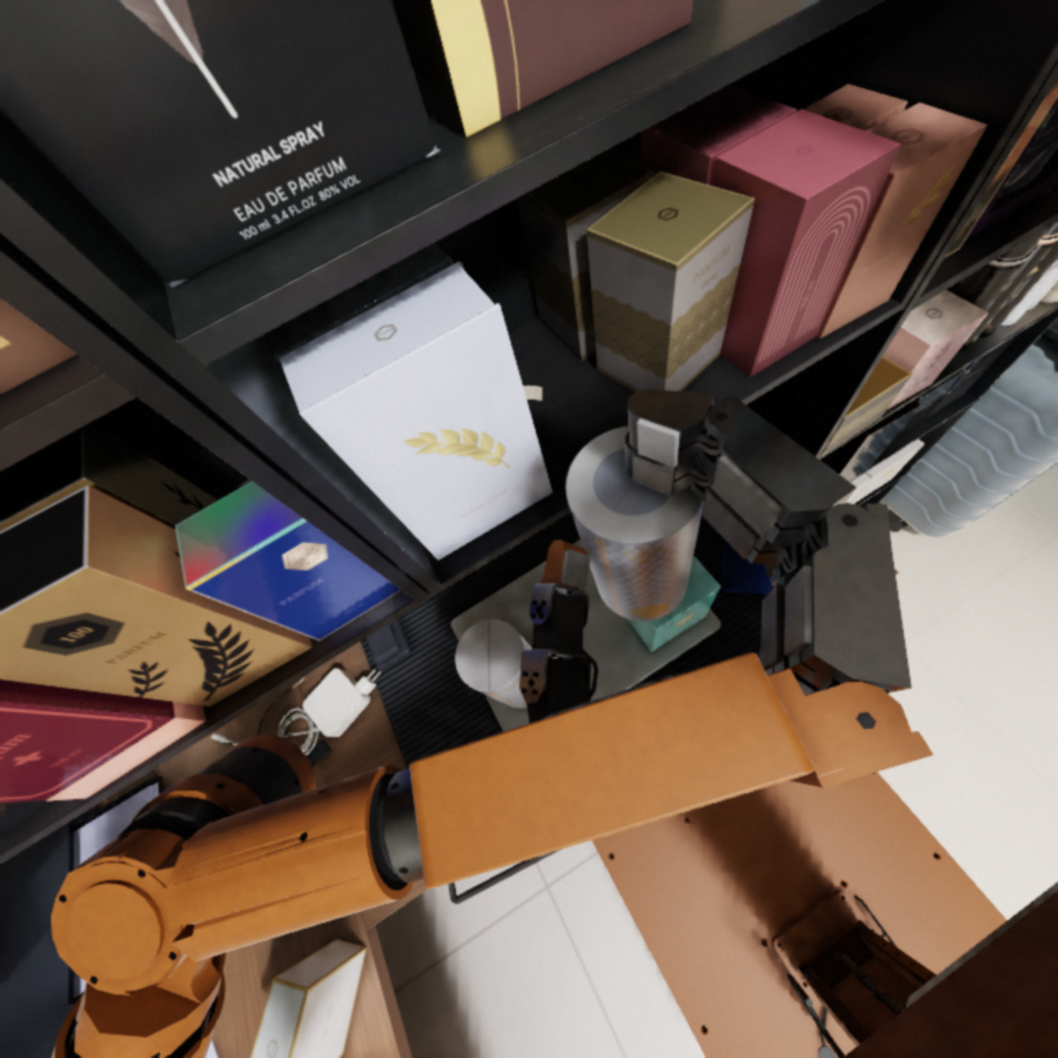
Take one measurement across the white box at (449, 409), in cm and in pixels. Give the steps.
Real span ≈ 12.6 cm
Opposite edges: (347, 465), (519, 372)
Span in the image = √((519 - 347)² + (465 - 372)²) = 196 px
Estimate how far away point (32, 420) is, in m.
0.166
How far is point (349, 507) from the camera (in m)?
0.280
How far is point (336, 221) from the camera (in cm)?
19.0
